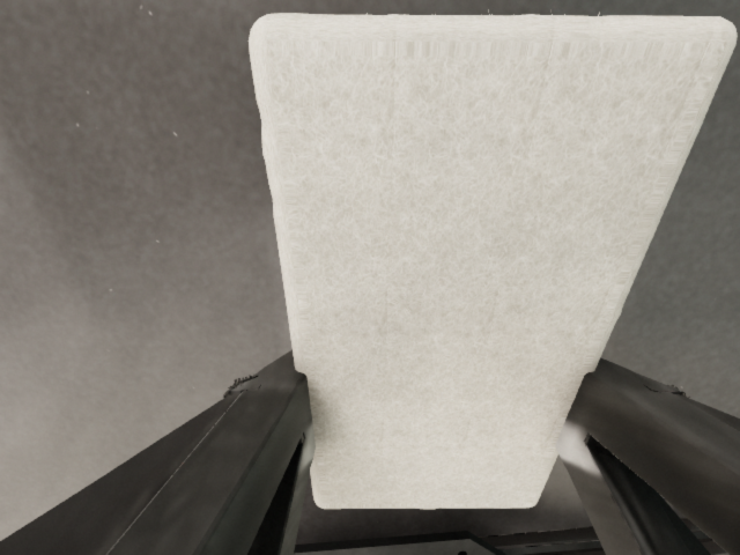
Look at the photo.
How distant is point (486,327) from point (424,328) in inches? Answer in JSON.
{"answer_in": 0.4}

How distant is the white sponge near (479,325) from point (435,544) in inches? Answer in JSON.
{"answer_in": 5.5}

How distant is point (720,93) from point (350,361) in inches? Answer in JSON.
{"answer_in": 6.6}

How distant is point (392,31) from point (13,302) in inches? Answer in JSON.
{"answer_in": 8.1}

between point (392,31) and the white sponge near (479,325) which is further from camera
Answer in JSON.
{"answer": "white sponge near (479,325)"}

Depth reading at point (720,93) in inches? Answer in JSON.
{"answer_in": 5.6}

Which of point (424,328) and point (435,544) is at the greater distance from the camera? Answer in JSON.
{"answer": "point (435,544)"}

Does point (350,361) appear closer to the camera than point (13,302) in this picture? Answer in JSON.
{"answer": true}

